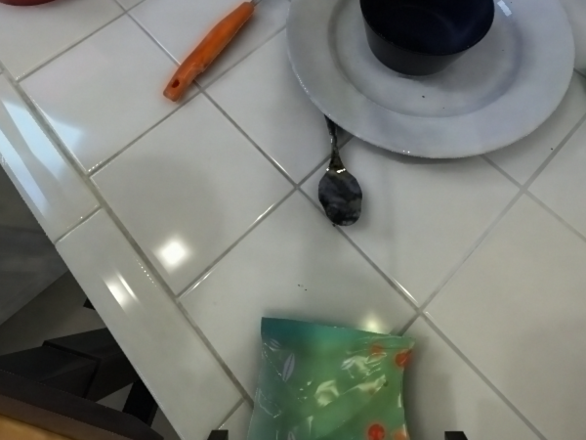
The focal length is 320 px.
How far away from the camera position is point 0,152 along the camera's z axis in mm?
255

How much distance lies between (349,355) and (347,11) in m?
0.246

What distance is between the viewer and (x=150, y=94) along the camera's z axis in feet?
0.816

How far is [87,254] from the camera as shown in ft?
0.761

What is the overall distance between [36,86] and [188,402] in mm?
261

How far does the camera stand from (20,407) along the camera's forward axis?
1.219 feet

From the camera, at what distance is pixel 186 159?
236 mm

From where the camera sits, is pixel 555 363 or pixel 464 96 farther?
pixel 464 96

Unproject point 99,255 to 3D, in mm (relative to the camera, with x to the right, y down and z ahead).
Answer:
(-123, 17, 231)

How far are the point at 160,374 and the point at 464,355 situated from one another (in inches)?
7.01

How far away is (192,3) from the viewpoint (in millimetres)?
260

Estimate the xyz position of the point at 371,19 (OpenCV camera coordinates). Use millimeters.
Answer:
(63, -161, 220)

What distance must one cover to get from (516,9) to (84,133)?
347 mm

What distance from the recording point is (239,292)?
21.5 centimetres

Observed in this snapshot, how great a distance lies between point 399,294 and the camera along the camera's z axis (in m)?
0.202

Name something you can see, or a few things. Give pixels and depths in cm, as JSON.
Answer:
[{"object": "fish slice", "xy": [211, 41], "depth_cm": 23.3}, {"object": "black measuring cup", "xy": [418, 24], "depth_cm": 21.9}]

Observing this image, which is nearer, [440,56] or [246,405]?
[440,56]
